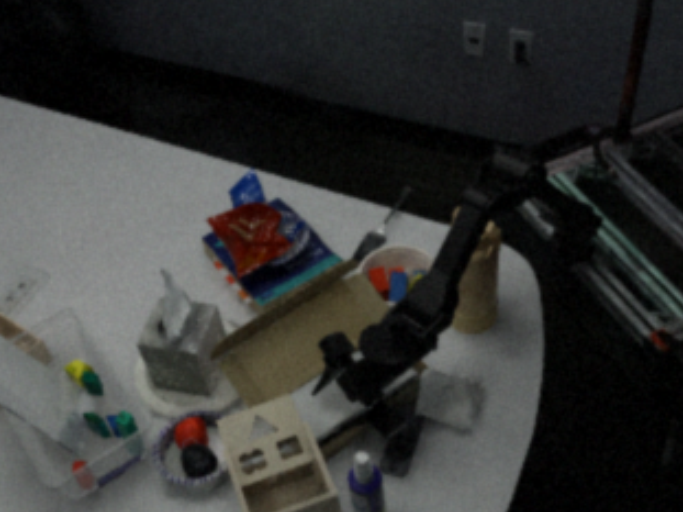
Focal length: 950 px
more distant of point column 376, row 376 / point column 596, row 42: Point column 596, row 42
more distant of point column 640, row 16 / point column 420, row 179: Point column 420, row 179
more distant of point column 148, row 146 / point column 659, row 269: Point column 148, row 146
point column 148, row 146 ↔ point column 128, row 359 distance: 0.6m
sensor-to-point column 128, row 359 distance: 1.8m
